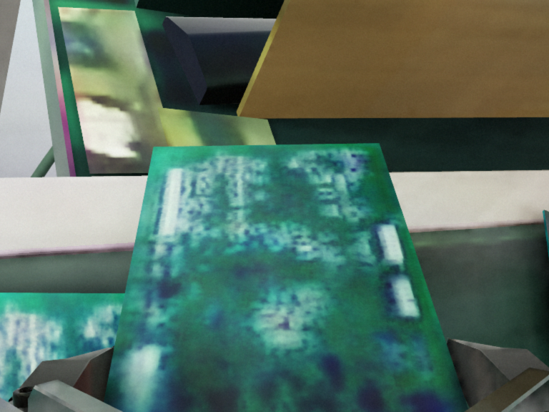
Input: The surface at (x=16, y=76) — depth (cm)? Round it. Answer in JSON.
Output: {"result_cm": 145}
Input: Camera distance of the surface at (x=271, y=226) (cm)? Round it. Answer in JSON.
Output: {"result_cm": 27}
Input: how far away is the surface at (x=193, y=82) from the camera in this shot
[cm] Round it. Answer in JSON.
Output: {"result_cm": 43}
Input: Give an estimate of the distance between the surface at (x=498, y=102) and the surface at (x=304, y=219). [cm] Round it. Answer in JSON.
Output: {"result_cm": 30}
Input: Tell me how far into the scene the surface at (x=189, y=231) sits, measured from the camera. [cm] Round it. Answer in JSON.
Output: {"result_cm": 27}
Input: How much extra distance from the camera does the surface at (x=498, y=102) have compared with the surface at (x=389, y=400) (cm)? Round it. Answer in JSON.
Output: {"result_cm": 32}
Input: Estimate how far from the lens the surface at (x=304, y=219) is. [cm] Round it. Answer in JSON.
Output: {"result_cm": 27}
